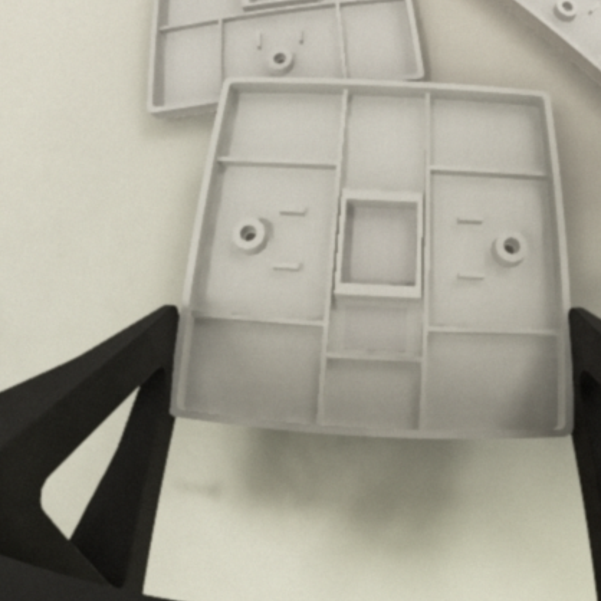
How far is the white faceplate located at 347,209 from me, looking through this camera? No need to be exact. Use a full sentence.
By my estimate, the white faceplate located at 347,209 is 13 cm from the camera.
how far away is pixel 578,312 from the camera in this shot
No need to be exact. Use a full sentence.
From where the picture was taken, pixel 578,312 is about 11 cm away.
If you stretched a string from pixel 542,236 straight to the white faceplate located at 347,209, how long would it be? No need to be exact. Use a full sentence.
The straight-line distance between pixel 542,236 and the white faceplate located at 347,209 is 5 cm.
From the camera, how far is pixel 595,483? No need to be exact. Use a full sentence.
The scene depth at pixel 595,483 is 9 cm.
